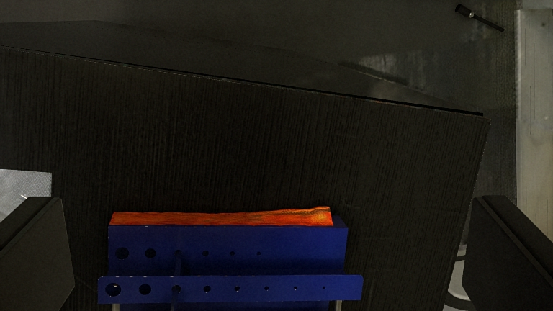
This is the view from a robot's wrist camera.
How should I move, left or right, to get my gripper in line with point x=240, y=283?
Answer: left
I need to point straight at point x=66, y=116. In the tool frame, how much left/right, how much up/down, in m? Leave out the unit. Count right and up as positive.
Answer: (-0.159, -0.040)
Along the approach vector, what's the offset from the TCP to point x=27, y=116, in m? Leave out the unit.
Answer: 0.271
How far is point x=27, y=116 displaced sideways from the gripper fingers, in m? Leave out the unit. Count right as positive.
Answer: -0.187
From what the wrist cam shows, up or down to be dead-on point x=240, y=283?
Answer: down
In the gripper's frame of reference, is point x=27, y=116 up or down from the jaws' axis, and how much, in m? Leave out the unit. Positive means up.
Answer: -0.039
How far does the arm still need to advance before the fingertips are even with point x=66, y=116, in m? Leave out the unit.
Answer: 0.275
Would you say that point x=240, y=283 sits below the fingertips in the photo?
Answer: yes
